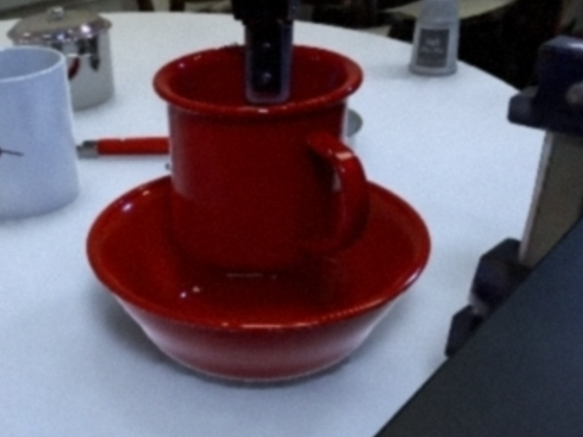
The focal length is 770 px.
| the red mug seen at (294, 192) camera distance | 0.332 m |
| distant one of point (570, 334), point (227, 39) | Point (227, 39) |
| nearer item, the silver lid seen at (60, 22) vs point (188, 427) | Point (188, 427) |
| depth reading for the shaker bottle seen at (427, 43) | 0.755 m |
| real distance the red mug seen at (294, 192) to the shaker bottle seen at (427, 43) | 0.466 m |
